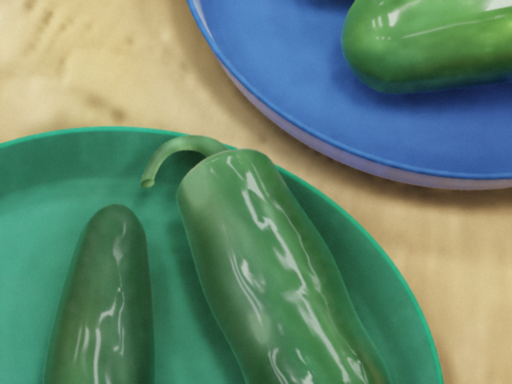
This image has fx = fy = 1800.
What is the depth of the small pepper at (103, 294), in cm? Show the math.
Real span ≈ 2.7 cm
Edge pixels: (60, 294), (151, 294)
Span in the image = 151 - 60 = 91 px
Distance = focal length * real span / span in the image = 1800 * 2.7 / 91 = 53.4 cm
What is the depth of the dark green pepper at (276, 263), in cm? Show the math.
Real span ≈ 3.9 cm
Edge pixels: (207, 301), (323, 239)
Span in the image = sqrt((323 - 207)^2 + (301 - 239)^2) = 132 px
Distance = focal length * real span / span in the image = 1800 * 3.9 / 132 = 53.2 cm
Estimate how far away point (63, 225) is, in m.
0.558
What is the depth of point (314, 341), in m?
0.506
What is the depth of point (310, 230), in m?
0.533
